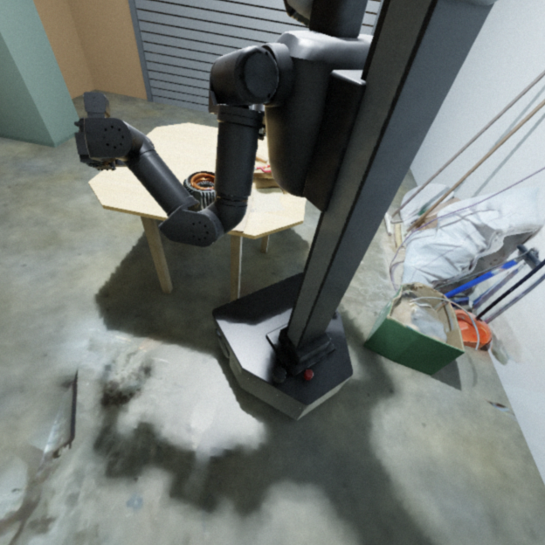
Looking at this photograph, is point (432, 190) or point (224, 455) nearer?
point (224, 455)

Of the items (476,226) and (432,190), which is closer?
(476,226)

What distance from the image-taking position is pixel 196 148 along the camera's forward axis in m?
1.414

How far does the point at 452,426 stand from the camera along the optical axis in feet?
4.553

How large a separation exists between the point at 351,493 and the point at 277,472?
32.5 centimetres

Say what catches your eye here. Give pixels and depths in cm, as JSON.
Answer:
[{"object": "orange dustpan", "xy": [482, 328], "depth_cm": 176.7}, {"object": "green cardboard box", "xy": [427, 329], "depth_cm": 148.9}]

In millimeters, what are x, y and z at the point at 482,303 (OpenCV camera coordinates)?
(1432, 211, 1844)

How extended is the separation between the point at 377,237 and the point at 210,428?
6.441 ft

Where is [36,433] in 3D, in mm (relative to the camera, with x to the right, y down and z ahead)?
(-1008, 687, 1136)

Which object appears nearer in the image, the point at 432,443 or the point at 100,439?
the point at 100,439

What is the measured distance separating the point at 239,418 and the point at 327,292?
32.77 inches

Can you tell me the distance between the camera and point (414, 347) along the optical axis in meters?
1.449

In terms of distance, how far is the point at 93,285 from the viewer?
1.665 m

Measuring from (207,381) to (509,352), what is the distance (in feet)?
5.666

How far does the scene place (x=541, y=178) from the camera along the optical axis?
5.229ft

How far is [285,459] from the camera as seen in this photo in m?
1.197

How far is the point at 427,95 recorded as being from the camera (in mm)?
469

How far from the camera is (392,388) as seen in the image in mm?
1481
